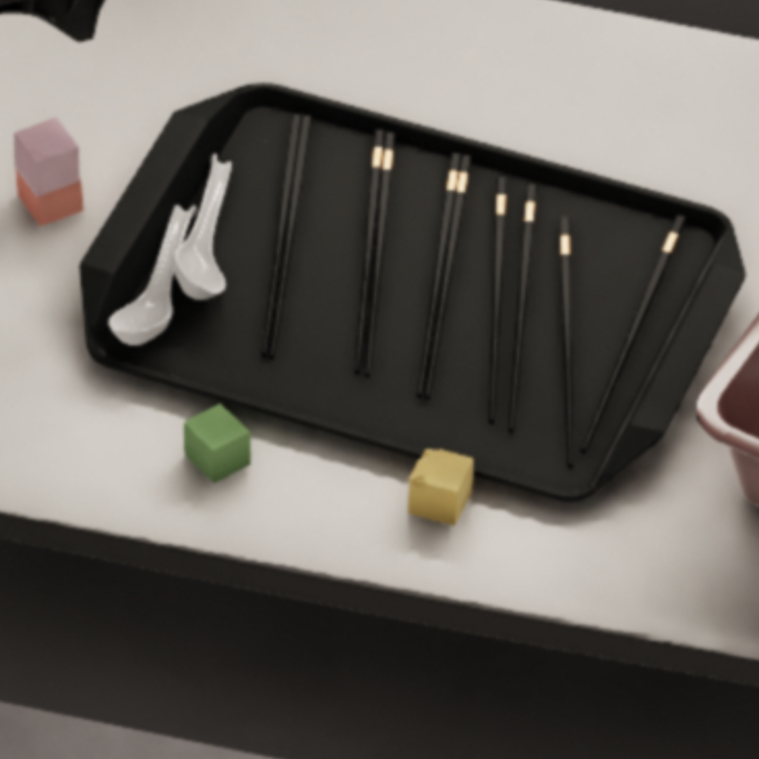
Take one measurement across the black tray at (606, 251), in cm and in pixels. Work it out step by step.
True size: about 42.6 cm
Opposite edges: (118, 201), (696, 372)
Size in the image = sqrt((696 - 118)^2 + (372 - 201)^2) = 603 px
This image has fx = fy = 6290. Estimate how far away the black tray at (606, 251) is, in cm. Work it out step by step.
Distance = focal length * true size / size in the image = 6290 * 42.6 / 603 = 444.4 cm
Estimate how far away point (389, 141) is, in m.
4.438
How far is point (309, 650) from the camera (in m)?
4.357
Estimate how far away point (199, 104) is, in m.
4.437
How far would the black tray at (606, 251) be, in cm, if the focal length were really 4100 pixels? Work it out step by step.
Distance = focal length * true size / size in the image = 4100 * 42.6 / 603 = 289.7 cm
